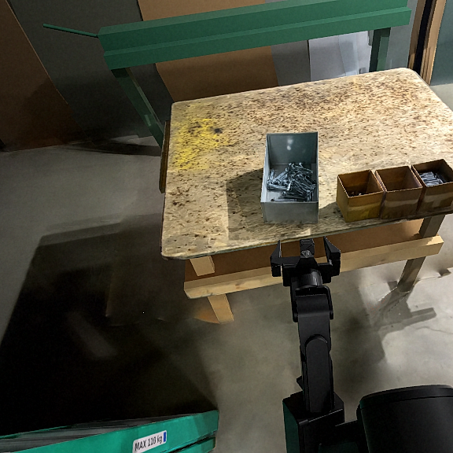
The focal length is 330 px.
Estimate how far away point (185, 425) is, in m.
1.138
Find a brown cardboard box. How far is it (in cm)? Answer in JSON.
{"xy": [396, 185], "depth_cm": 110.5}
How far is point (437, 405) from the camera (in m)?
0.363
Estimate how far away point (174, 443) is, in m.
1.034
